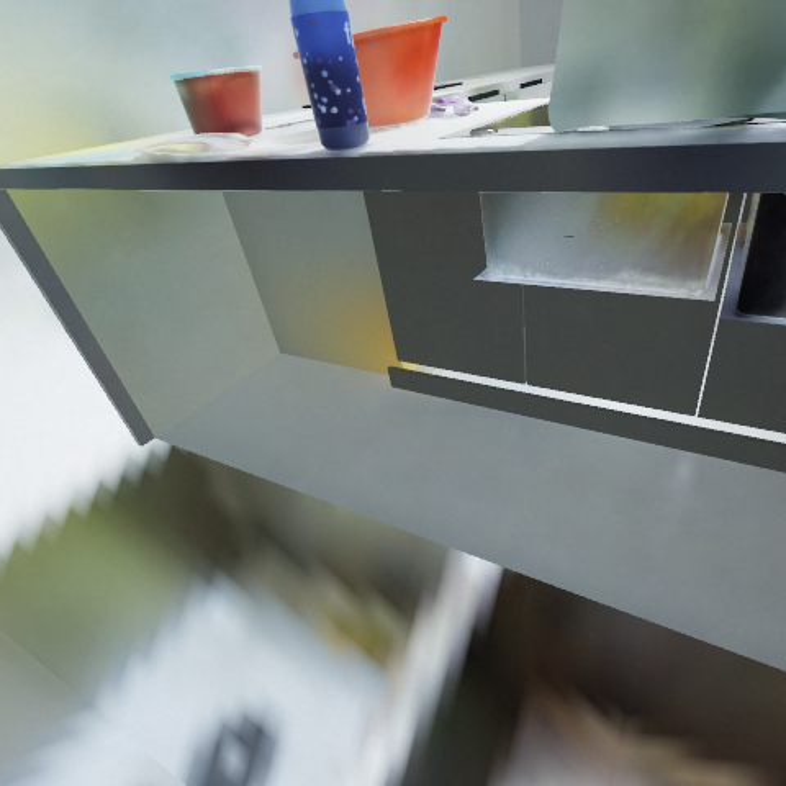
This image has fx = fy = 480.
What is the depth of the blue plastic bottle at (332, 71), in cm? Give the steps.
Physical span ≈ 6.4 cm
Edges: (304, 77), (358, 67)
Span in the image = √((358 − 304)² + (77 − 67)²) = 55 px
Depth = focal length × physical span / span in the image = 480 × 6.4 / 55 = 55.9 cm
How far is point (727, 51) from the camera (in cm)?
39.7
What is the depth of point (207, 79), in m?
0.815
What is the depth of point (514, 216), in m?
0.666
